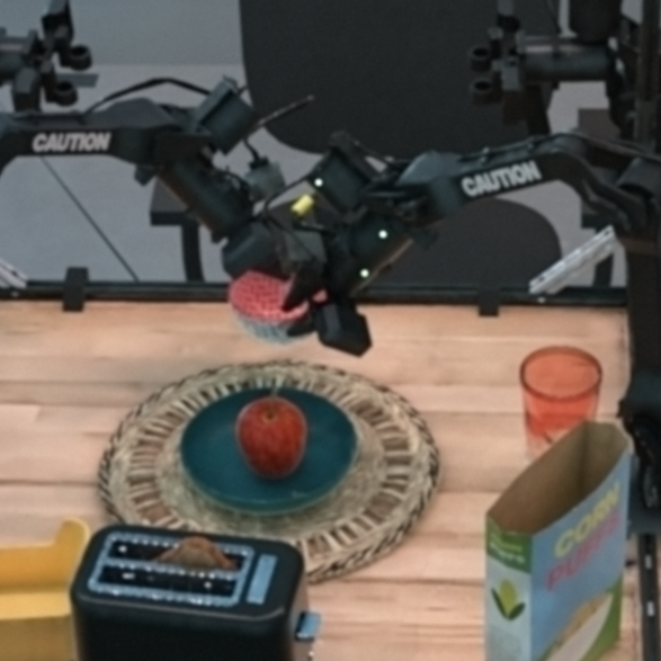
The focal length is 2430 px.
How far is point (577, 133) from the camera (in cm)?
240.5
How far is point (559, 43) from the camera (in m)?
2.963
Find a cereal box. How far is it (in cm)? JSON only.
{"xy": [545, 599], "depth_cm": 228.7}
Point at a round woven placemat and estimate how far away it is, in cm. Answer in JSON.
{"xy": [360, 474], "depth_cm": 267.9}
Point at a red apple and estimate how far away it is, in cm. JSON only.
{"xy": [257, 425], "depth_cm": 261.5}
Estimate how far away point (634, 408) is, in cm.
252.5
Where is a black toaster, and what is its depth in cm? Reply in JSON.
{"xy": [240, 622], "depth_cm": 228.8}
